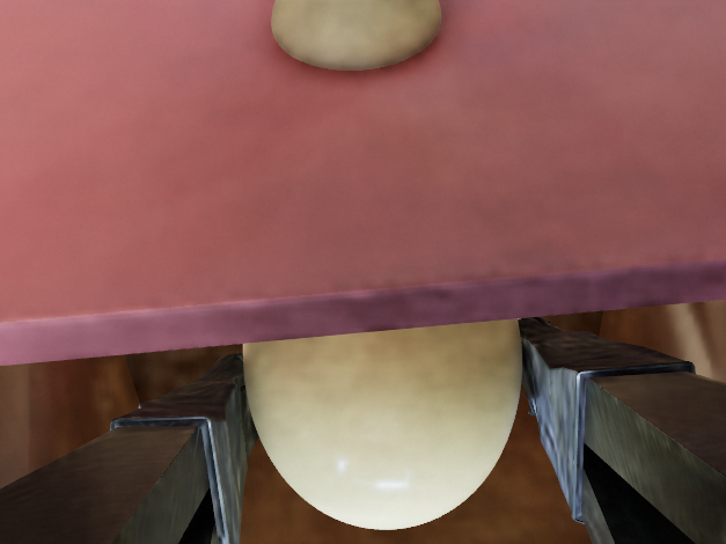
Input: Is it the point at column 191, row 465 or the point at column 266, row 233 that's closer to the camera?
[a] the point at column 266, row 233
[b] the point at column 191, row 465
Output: a
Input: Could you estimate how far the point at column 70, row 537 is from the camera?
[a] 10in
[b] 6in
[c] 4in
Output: c
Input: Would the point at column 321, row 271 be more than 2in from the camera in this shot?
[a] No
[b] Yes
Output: b
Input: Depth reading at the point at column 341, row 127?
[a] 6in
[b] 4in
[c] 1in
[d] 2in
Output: b
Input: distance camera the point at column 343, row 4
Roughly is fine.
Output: 4in
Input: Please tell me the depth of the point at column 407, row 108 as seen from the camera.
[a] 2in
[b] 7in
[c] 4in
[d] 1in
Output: c
